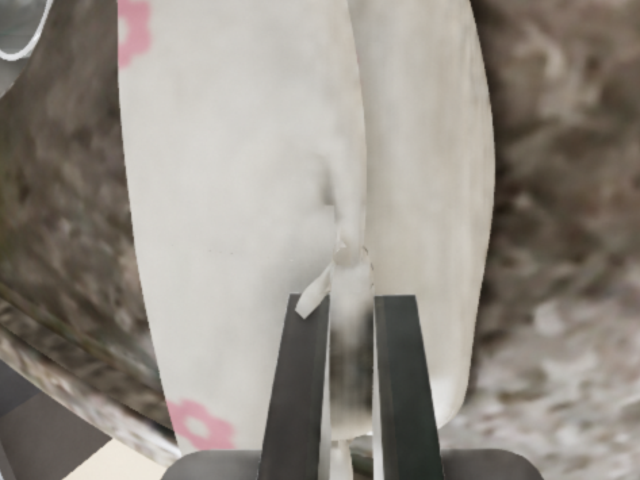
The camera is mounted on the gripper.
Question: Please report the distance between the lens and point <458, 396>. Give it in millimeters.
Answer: 126 mm

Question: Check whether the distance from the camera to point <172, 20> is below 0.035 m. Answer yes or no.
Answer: No

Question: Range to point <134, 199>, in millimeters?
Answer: 98 mm

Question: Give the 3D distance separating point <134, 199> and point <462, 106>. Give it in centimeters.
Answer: 7.2 cm

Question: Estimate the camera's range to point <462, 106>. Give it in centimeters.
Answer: 10.1 cm

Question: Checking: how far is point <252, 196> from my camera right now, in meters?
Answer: 0.087 m

